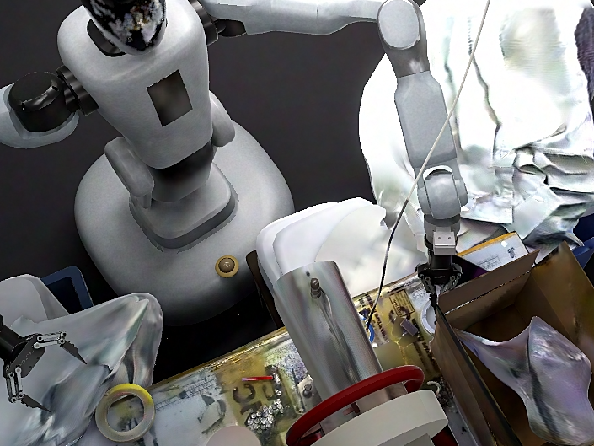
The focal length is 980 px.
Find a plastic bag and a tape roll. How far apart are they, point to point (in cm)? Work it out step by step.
Plastic bag: pixel (535, 369), depth ≈ 183.0 cm
Tape roll: pixel (149, 418), depth ≈ 197.1 cm
Offset across the image ≈ 76.9 cm
Depth offset = 197.1 - 183.0 = 14.1 cm
Total distance = sqrt(offset across the image^2 + depth offset^2) = sqrt(76.9^2 + 14.1^2) = 78.2 cm
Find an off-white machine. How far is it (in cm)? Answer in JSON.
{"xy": [323, 334], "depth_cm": 171.0}
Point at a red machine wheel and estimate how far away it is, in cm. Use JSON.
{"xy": [309, 422], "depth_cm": 157.7}
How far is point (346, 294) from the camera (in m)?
1.770
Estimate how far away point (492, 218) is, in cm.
238.2
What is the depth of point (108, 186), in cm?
273.2
